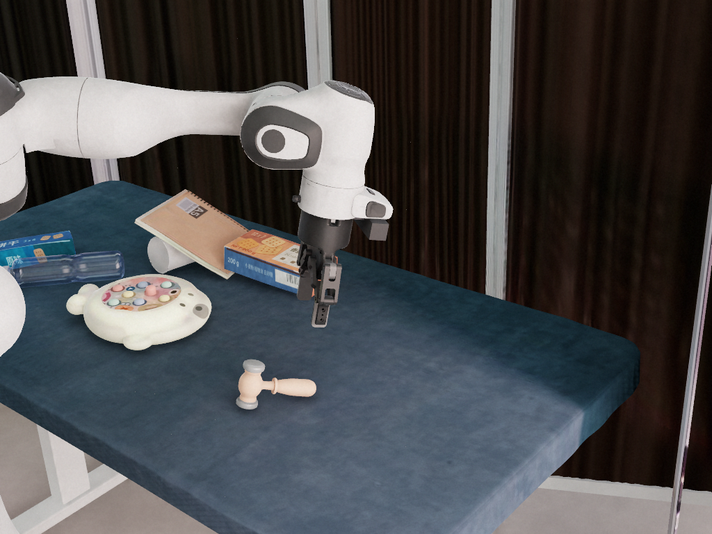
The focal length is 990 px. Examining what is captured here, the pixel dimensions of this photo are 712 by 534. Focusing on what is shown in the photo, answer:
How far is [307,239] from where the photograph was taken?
4.549ft

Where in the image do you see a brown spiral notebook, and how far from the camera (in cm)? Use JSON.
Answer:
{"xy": [191, 229], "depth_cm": 194.3}

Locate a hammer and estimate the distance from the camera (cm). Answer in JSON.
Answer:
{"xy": [251, 384], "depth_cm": 146.4}

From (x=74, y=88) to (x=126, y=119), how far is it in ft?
0.261

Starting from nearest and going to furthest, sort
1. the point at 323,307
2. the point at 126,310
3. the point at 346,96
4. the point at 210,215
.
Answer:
the point at 346,96 → the point at 323,307 → the point at 126,310 → the point at 210,215

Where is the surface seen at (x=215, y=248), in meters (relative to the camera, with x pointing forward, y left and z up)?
(1.931, 0.275, 0.036)

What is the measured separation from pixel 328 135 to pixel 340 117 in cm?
2.8

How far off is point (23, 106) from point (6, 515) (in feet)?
1.705

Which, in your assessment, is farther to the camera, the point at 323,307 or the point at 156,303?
the point at 156,303

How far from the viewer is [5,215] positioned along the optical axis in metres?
1.327

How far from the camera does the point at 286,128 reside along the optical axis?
130.5cm

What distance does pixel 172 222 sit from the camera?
6.346ft

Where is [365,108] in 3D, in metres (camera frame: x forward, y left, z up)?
(1.321, -0.013, 0.212)

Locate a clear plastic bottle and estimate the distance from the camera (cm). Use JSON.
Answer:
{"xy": [62, 272], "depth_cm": 187.5}

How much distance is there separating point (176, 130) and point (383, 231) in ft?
1.084

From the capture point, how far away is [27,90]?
4.310ft

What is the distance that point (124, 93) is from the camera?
52.03 inches

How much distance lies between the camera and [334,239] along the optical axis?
1382mm

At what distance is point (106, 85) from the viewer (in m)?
1.323

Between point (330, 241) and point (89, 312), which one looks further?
point (89, 312)
